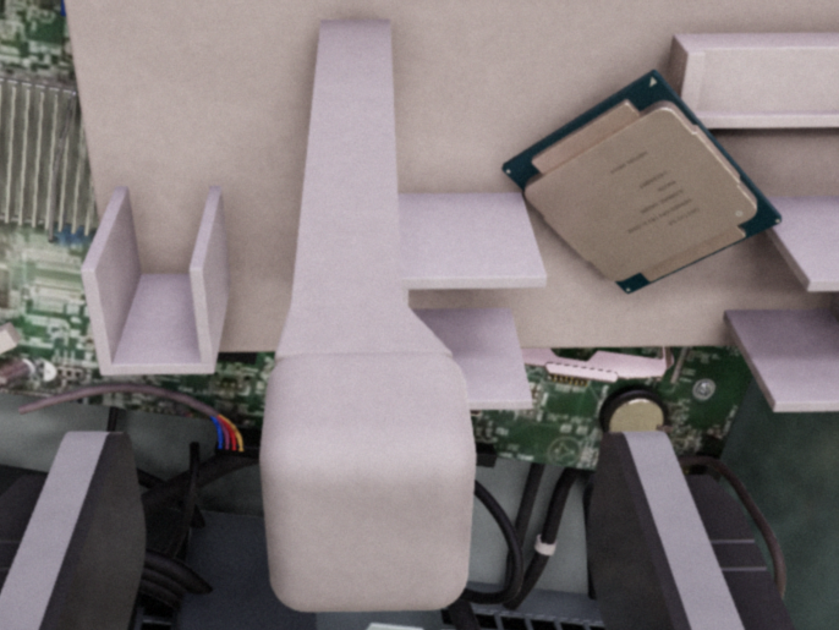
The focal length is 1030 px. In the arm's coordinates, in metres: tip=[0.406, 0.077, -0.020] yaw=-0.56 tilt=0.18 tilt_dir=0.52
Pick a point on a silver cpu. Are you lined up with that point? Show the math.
Silver cpu: pixel (647, 146)
Going straight down, the gripper lands at: (357, 440)
Gap right in the picture ≈ 0.075 m
Gap up in the picture ≈ 0.013 m
Picture right, in the arm's axes = (cos(yaw), sin(yaw)) = (cos(-0.56), sin(-0.56)) = (0.847, -0.531)
Picture up, in the arm's axes = (-sin(yaw), cos(yaw)) = (0.531, 0.847)
Move = gap right · picture right + gap up · picture up = 0.075 · (0.847, -0.531) + 0.013 · (0.531, 0.847) = (0.070, -0.029) m
Goal = tip + move = (0.406, 0.077) + (0.070, -0.029) = (0.476, 0.048) m
Length of the move = √(0.070² + (-0.029)²) = 0.076 m
Lined up (within 0.02 m)? 0.076 ≥ 0.02, so no
